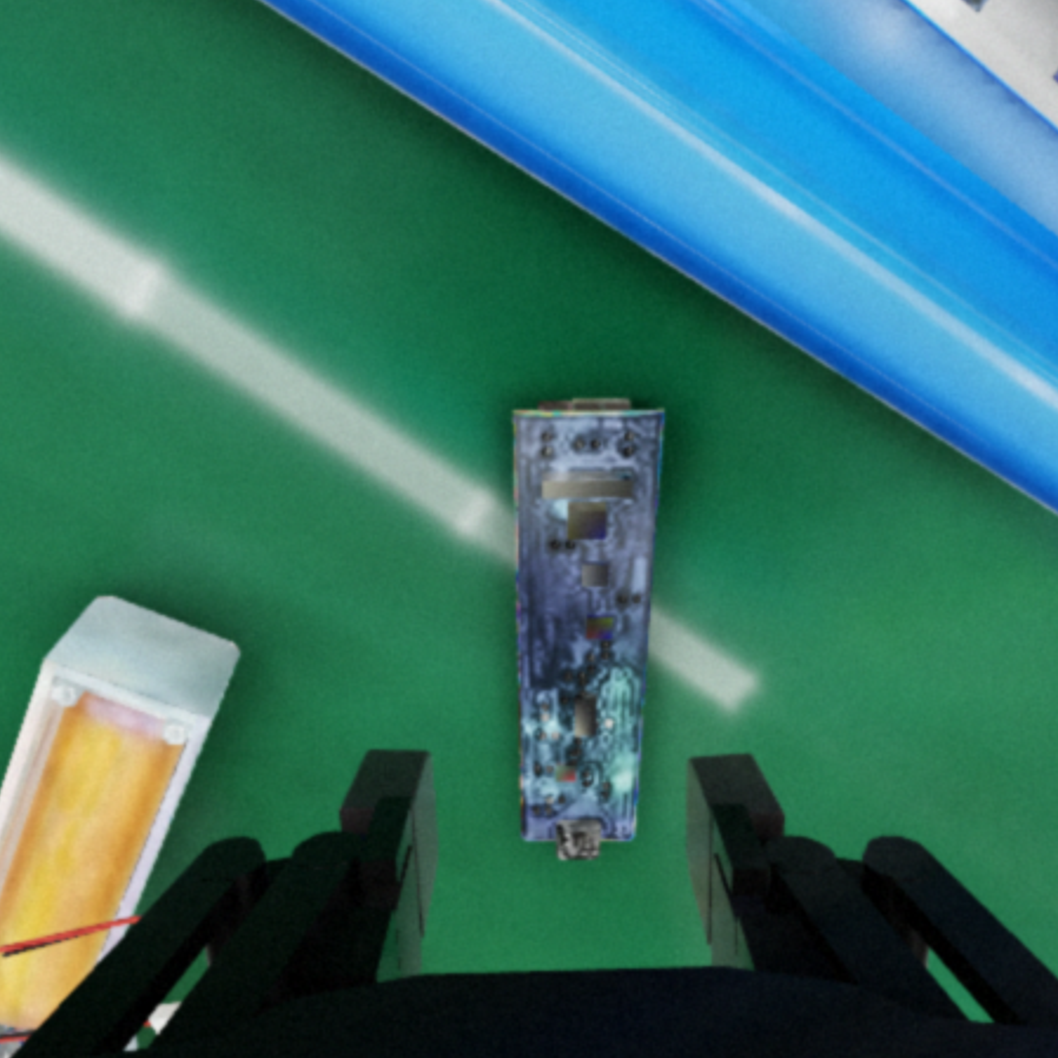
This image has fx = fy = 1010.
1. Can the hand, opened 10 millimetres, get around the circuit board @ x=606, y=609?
No.
